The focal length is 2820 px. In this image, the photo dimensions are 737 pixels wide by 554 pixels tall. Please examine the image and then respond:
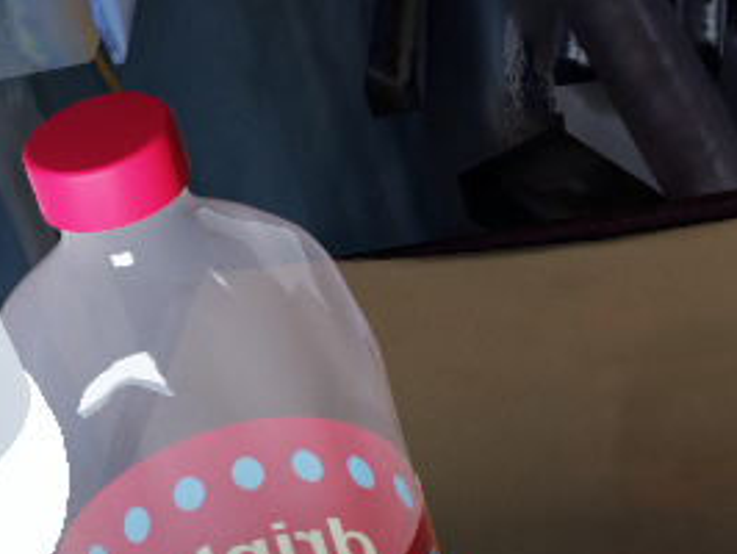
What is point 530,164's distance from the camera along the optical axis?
160.8 centimetres

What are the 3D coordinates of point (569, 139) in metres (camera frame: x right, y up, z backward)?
(0.115, 0.079, -1.621)

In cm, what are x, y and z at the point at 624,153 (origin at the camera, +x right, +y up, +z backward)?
(17.2, 8.3, -189.2)

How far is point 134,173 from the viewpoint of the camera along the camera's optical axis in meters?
0.526

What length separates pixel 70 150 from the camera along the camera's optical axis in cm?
53.2

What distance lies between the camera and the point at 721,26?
4.524 feet

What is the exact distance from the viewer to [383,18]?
152.6 cm

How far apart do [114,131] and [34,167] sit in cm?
1.7

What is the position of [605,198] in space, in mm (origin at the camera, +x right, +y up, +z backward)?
(131, 44, -1563)

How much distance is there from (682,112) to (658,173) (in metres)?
0.032

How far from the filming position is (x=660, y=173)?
118.1 cm

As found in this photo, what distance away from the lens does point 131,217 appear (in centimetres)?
52.9

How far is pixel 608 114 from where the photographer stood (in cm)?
192.5

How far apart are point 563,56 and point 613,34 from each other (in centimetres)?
22.3

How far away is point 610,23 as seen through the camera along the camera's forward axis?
1.152 meters

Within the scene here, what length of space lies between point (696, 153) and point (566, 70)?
21.5 cm
